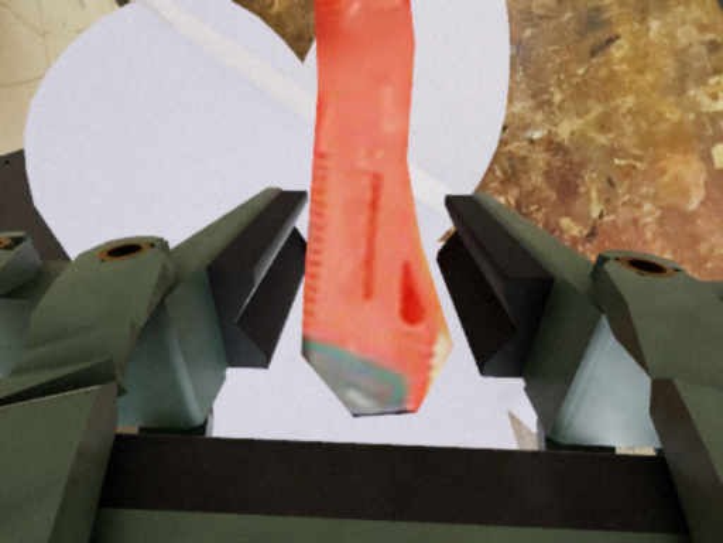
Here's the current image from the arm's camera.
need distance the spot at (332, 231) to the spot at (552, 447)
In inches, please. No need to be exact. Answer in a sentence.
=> As the crow flies, the spot at (332, 231) to the spot at (552, 447) is 3 inches.
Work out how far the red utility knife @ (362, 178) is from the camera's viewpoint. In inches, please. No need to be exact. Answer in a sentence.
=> The red utility knife @ (362, 178) lies at roughly 4 inches from the camera.
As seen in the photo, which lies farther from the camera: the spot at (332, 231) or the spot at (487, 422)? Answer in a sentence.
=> Given the spot at (332, 231) and the spot at (487, 422), the farther one from the lens is the spot at (487, 422).
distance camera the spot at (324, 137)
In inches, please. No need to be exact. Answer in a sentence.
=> The scene depth at the spot at (324, 137) is 4 inches.
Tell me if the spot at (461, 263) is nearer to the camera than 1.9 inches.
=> No.
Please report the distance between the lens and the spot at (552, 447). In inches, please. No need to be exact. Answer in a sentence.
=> The camera's distance to the spot at (552, 447) comes out to 2 inches.
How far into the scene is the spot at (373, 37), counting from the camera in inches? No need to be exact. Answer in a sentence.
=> Measured from the camera, the spot at (373, 37) is 4 inches away.
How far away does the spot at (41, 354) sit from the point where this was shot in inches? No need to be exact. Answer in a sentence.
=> The spot at (41, 354) lies at roughly 1 inch from the camera.
